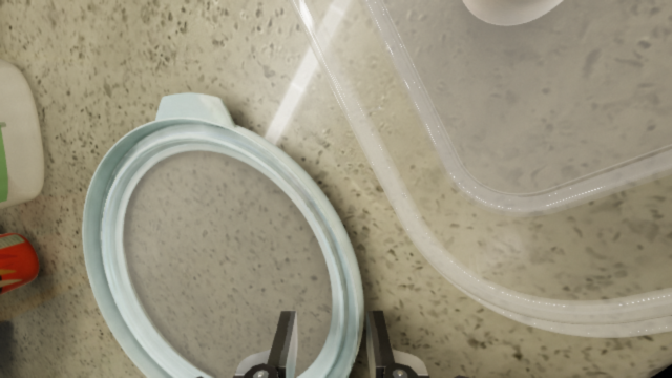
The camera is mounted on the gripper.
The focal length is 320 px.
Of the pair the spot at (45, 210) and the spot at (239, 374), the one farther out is the spot at (45, 210).
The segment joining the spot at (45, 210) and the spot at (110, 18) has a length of 0.162 metres.
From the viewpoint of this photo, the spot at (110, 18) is 0.184 metres away.
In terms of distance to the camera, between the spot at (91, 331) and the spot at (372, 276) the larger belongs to the spot at (91, 331).
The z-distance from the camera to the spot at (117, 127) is 0.201 metres.
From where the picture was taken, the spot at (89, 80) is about 0.201 metres away.
